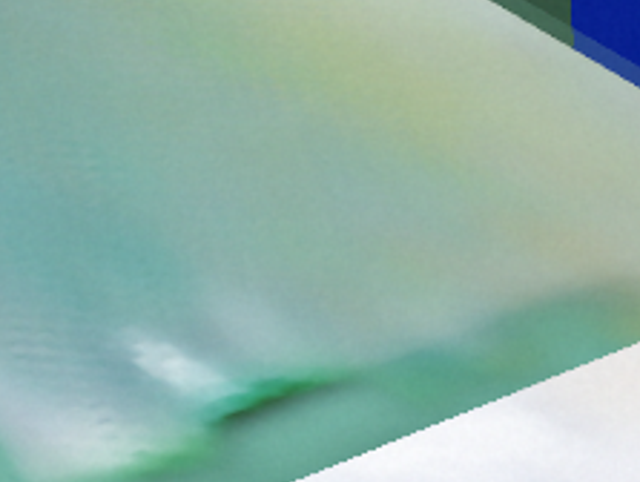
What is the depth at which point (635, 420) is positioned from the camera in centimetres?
104.8

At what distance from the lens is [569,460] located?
1.036 meters

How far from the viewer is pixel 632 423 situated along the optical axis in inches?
41.22

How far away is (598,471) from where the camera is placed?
3.385ft

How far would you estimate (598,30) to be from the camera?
97.97 inches
